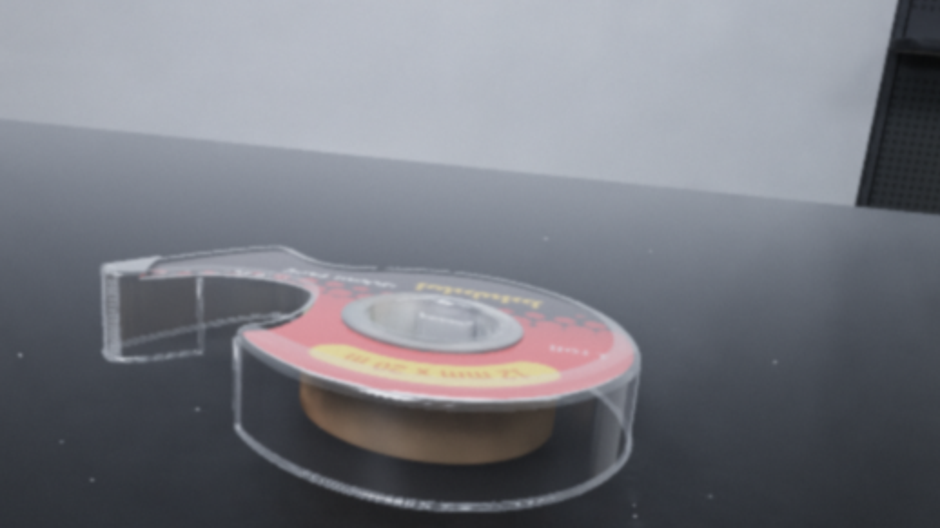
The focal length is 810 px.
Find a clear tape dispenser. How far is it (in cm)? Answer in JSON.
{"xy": [389, 371], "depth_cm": 10.8}
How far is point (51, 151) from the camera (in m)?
0.39
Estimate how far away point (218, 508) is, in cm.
10.2
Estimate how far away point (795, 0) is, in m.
0.89
